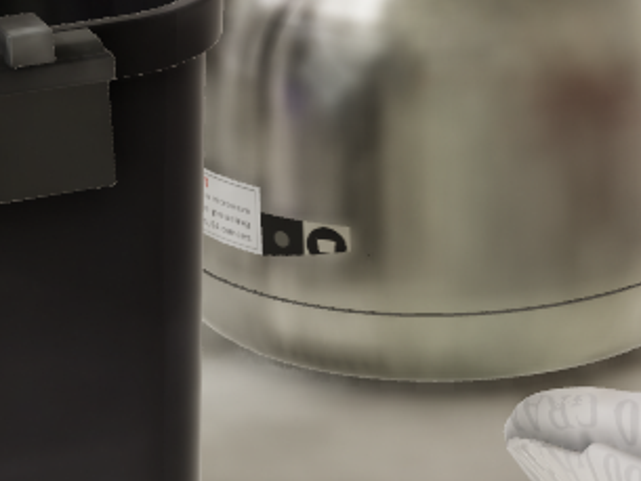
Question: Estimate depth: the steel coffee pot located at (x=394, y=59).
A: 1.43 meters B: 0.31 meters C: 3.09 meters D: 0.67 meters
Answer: A

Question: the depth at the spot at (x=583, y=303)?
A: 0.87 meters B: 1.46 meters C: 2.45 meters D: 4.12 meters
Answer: B

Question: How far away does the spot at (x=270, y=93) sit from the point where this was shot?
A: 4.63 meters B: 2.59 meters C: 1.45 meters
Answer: C

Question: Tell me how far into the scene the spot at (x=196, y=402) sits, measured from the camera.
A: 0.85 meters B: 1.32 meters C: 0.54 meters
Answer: B

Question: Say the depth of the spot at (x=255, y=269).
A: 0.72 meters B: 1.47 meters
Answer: B

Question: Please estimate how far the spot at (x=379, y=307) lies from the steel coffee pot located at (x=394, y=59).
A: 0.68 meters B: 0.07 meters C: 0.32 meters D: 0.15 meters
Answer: B

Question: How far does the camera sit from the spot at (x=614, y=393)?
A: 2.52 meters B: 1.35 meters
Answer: B

